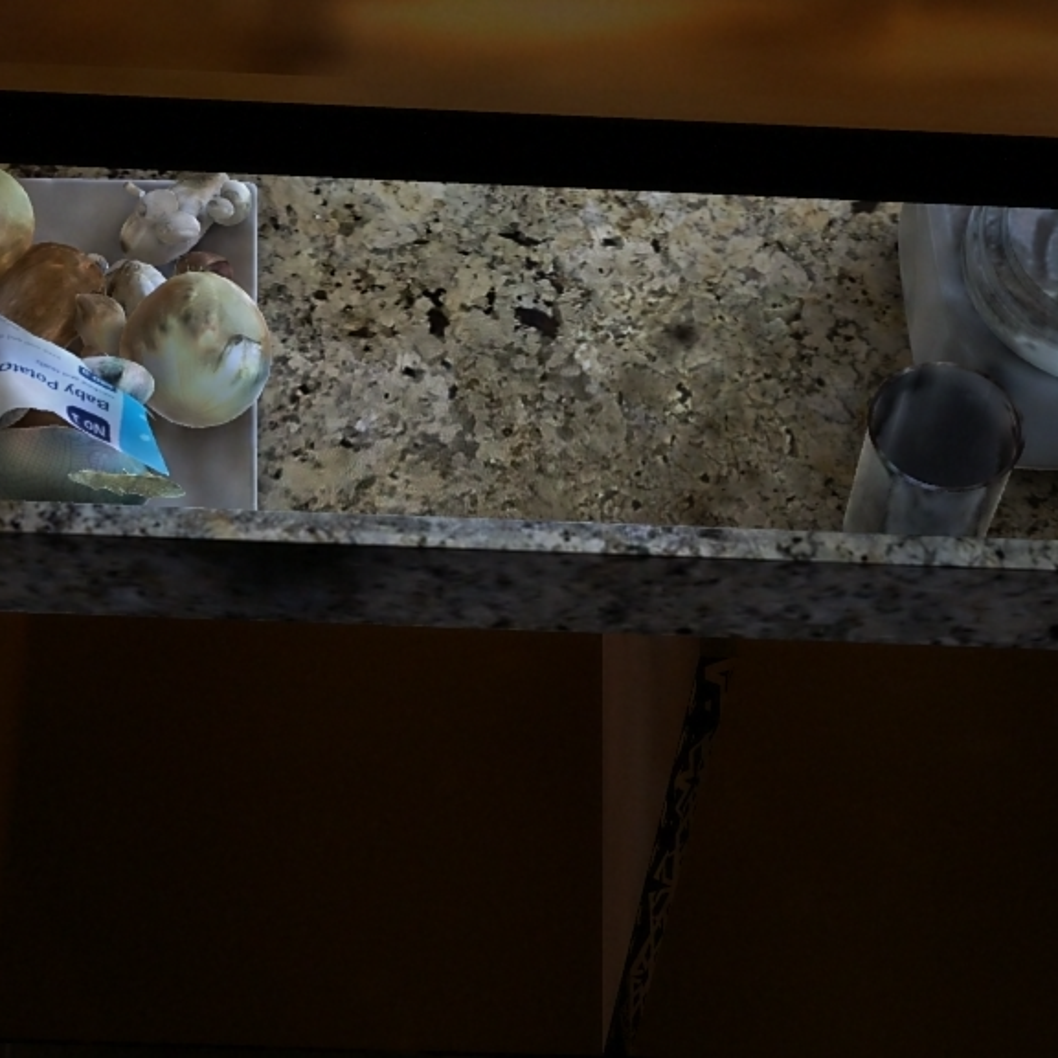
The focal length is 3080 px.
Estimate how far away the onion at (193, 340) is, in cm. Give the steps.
Physical span ≈ 9.3 cm
Edge pixels: (159, 285), (239, 414)
Span in pixels = √((239 − 159)² + (414 − 285)²) = 152 px
Distance = focal length × physical span / span in pixels = 3080 × 9.3 / 152 = 188.4 cm
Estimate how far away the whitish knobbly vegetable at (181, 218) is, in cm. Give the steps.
Physical span ≈ 8.2 cm
Edge pixels: (123, 226), (249, 210)
Span in pixels = √((249 − 123)² + (226 − 210)²) = 127 px
Distance = focal length × physical span / span in pixels = 3080 × 8.2 / 127 = 198.9 cm
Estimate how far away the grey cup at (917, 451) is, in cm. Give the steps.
Physical span ≈ 8.8 cm
Edge pixels: (865, 439), (1009, 472)
Span in pixels = √((1009 − 865)² + (472 − 439)²) = 148 px
Distance = focal length × physical span / span in pixels = 3080 × 8.8 / 148 = 183.1 cm
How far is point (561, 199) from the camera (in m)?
2.058
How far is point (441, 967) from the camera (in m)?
2.633
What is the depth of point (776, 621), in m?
1.890
